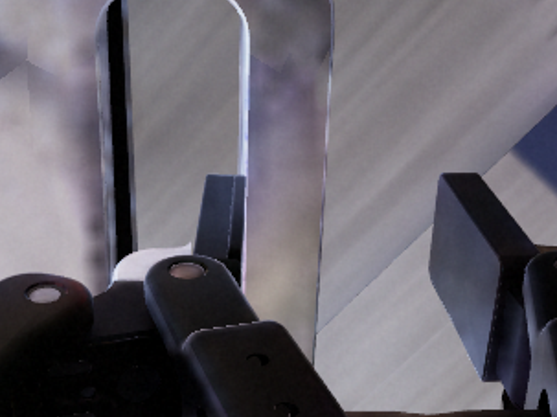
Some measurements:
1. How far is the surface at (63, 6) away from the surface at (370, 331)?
Just about 37.0 in.
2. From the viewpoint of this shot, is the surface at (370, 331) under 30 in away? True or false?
False
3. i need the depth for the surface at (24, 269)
Depth: 8.3 in.
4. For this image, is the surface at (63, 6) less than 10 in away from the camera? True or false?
True
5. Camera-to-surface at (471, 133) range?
40.0 in or so.
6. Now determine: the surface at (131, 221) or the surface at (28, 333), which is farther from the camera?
The surface at (131, 221) is further away.
